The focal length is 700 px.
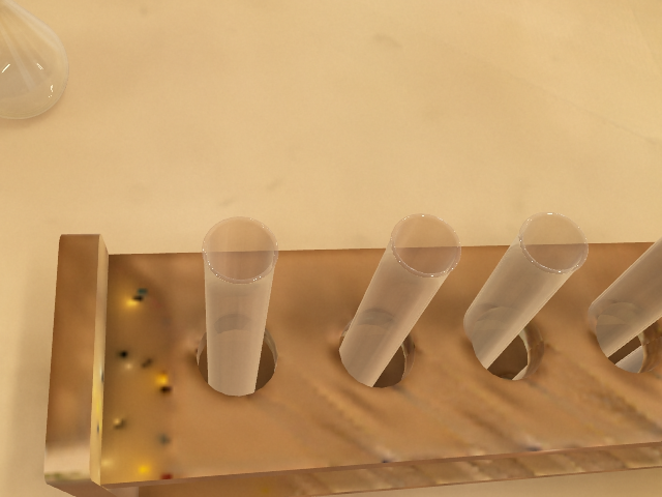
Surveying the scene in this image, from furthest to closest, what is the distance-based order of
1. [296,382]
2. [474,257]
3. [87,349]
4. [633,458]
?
[633,458] > [474,257] > [296,382] > [87,349]

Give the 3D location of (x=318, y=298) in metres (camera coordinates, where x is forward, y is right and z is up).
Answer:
(0.199, -0.004, -0.014)

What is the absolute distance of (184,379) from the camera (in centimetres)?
18.5

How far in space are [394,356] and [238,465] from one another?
0.409 feet

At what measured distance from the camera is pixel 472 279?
209 mm

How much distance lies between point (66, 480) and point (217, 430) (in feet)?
0.125

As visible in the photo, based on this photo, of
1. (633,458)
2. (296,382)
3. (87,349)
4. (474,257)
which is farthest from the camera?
(633,458)

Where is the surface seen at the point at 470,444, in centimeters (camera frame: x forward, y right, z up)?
(18.9, 3.8, -5.3)

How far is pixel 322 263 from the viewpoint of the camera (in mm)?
204

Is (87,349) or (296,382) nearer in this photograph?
(87,349)

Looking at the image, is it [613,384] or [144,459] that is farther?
[613,384]

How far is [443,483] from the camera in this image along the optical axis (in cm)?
27.4

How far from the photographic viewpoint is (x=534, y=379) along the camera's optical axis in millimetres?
199

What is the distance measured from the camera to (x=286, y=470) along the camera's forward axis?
0.180 metres

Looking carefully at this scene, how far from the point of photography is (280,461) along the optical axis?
0.180 meters

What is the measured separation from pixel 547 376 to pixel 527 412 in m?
0.013

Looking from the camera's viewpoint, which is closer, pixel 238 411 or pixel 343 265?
pixel 238 411

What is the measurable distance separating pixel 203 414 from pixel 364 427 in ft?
0.140

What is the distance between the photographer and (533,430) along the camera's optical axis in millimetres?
193

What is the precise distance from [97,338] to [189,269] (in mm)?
34

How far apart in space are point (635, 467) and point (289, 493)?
14.3 cm

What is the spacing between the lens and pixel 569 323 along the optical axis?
208 millimetres

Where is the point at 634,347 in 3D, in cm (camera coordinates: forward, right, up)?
(31.0, 13.4, -4.4)
